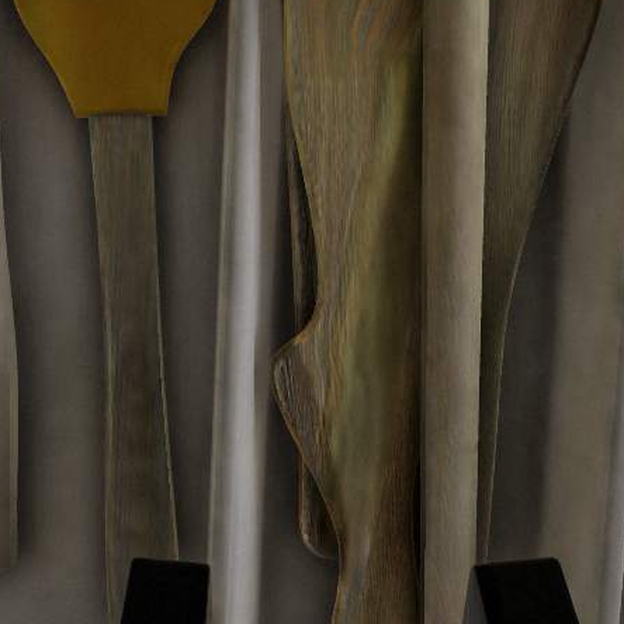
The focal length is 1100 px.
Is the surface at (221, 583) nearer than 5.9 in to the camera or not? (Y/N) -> N
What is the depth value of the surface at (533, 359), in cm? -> 30.4 cm
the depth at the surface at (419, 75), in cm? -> 25.3 cm
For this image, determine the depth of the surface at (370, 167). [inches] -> 10.2 in
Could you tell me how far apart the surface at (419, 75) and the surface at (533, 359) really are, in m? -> 0.091 m
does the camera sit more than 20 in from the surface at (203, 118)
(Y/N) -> N
